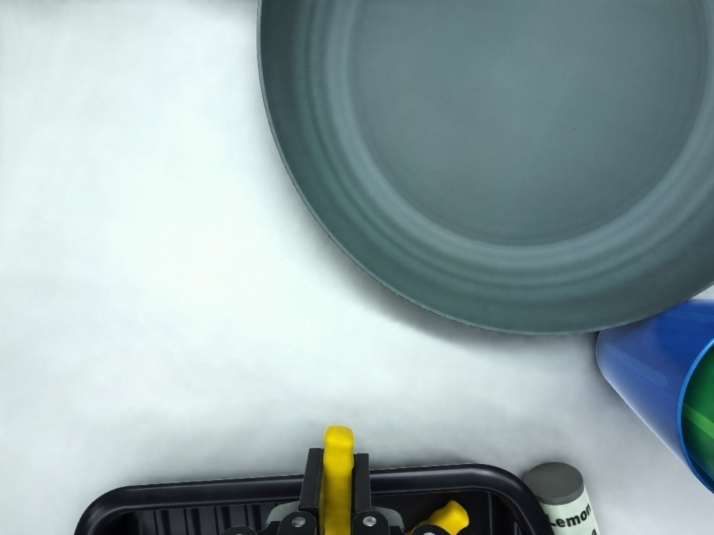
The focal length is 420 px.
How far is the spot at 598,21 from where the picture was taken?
about 8.0 inches
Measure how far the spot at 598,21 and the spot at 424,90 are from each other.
about 3.5 inches
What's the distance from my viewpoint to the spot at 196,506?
about 8.2 inches
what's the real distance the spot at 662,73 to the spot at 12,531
about 16.9 inches
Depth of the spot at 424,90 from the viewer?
about 8.2 inches
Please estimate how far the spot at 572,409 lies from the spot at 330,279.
about 5.9 inches
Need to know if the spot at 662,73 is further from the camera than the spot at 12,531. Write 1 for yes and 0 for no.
0
